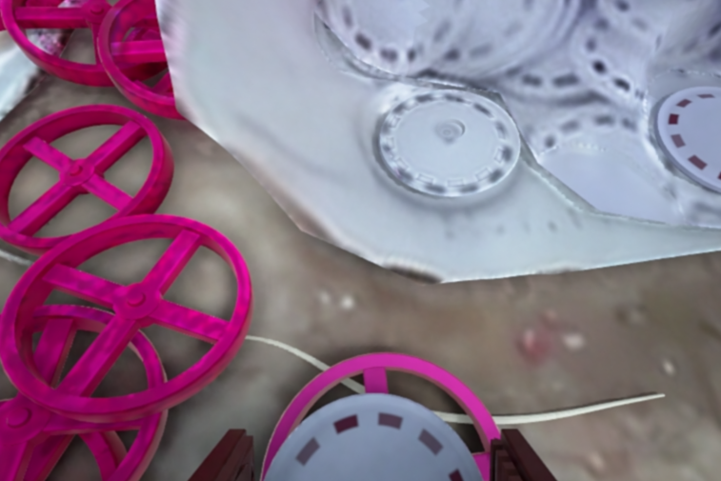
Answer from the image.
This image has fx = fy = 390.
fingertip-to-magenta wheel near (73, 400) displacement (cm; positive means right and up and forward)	(-7.3, 1.4, 0.9)
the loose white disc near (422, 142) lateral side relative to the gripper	right
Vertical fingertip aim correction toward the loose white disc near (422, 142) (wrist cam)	up
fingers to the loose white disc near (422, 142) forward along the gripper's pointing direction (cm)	5.9
